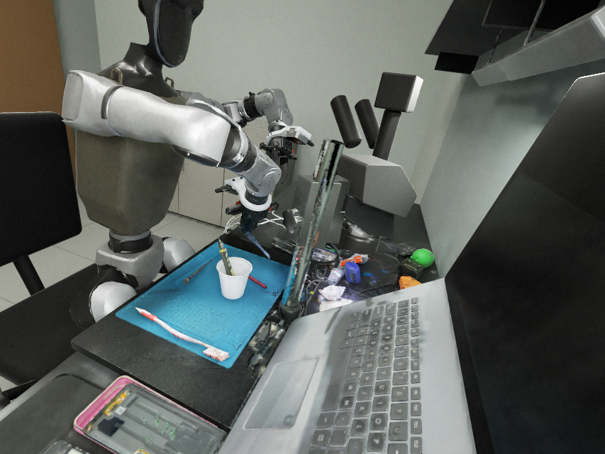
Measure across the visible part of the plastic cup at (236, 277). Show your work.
Actual size ≈ 8.3 cm
Edges: (232, 256), (240, 297)
Size in pixels = sqrt((240 - 232)^2 + (297 - 256)^2) = 42 px
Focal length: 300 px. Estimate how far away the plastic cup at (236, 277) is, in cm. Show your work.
Depth = focal length * actual size / size in pixels = 300 * 8.3 / 42 = 59.3 cm
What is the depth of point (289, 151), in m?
0.733
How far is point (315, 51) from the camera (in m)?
2.114
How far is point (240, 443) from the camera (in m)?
0.333
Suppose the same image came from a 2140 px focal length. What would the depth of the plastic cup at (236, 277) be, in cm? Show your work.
Depth = focal length * actual size / size in pixels = 2140 * 8.3 / 42 = 422.9 cm
